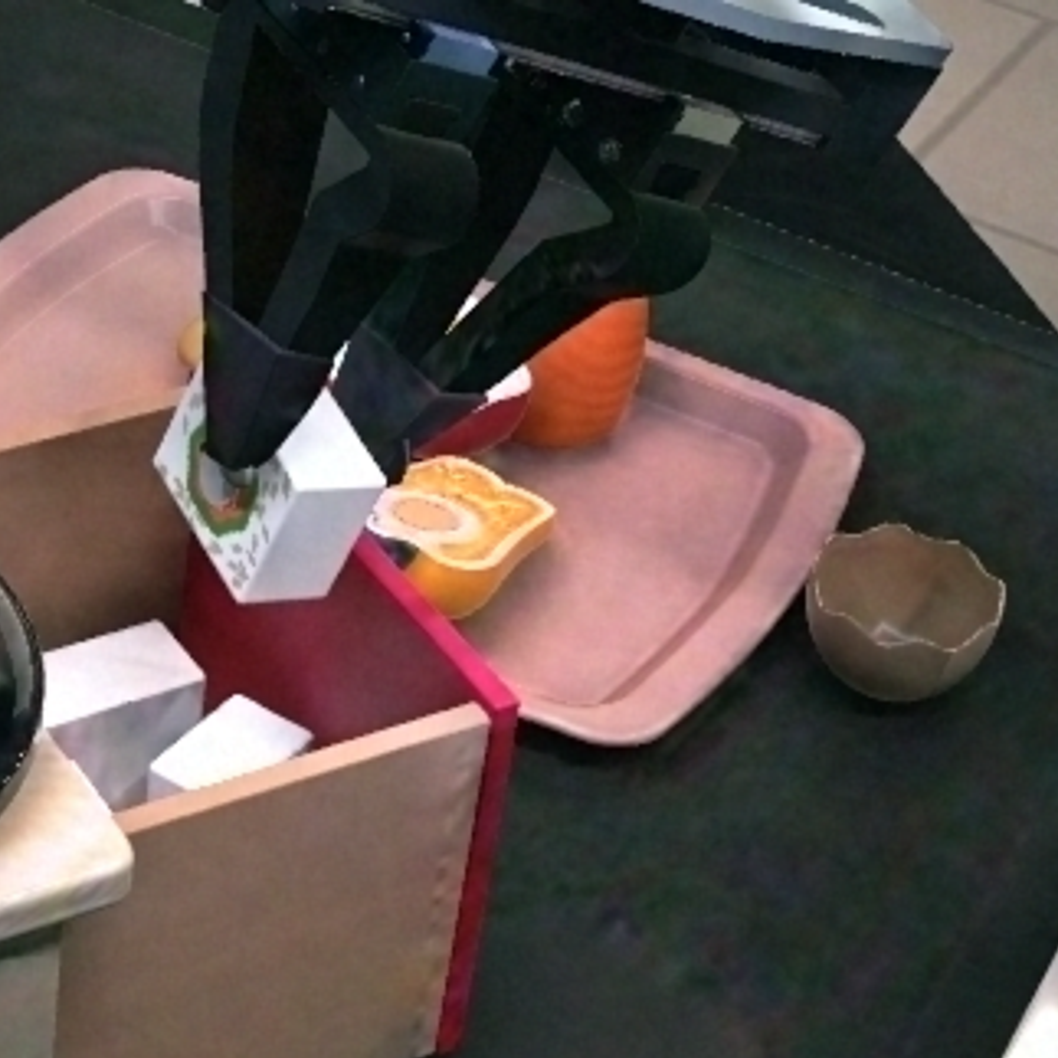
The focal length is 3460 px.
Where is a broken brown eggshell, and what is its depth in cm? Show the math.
Location: (892, 601)
Endpoints: (806, 585), (992, 643)
Size in the image = √((992 - 806)² + (643 - 585)²) = 195 px
Physical size ≈ 4.2 cm
Distance = focal length × physical size / size in the image = 3460 × 4.2 / 195 = 74.5 cm
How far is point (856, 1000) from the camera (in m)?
0.703
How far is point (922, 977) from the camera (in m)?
0.710
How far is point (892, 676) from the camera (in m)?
0.758
